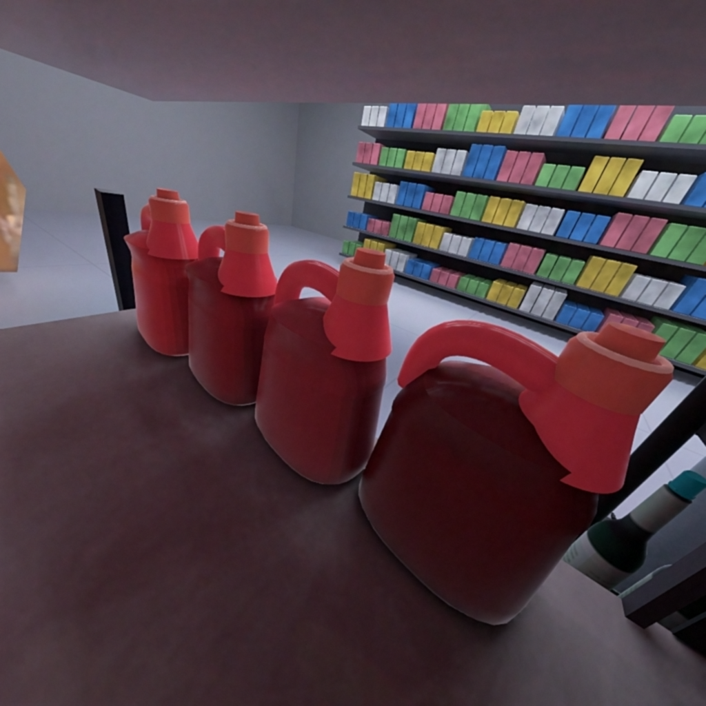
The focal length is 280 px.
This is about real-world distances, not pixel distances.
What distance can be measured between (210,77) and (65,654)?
43.5cm

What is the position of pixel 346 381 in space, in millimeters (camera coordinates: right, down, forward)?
(-5, 22, 217)

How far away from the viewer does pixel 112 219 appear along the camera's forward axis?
494 millimetres

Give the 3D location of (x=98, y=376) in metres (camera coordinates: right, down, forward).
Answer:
(-0.316, 0.029, 0.342)

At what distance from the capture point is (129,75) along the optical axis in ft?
0.99

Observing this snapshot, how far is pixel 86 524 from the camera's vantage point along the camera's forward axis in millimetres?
206

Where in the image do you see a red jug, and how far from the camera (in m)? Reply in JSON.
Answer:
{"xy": [491, 442], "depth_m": 0.148}

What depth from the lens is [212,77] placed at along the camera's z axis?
25.4 centimetres

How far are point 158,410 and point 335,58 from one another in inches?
13.92

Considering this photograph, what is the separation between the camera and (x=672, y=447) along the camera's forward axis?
0.919 feet

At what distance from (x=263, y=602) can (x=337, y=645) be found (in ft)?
0.18

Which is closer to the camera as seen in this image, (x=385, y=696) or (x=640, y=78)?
(x=640, y=78)

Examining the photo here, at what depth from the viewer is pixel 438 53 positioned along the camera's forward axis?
145 millimetres

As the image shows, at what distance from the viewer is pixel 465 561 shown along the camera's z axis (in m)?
0.18

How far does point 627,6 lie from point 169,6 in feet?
0.71

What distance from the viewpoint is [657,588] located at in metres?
0.20

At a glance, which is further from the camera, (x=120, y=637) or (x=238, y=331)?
(x=238, y=331)

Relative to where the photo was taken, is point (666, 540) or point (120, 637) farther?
point (666, 540)
